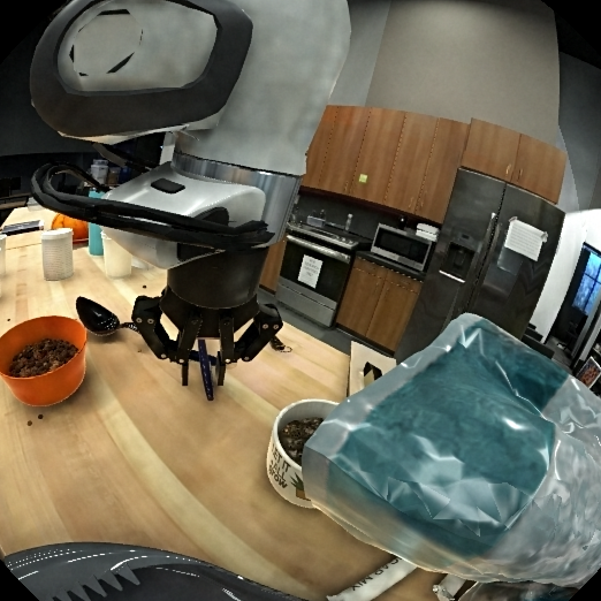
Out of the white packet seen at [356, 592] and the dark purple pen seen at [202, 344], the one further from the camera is the dark purple pen.
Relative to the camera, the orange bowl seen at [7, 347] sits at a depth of 166 mm.
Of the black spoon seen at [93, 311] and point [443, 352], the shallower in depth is point [443, 352].
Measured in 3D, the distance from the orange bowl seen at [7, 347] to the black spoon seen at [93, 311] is 149 mm.
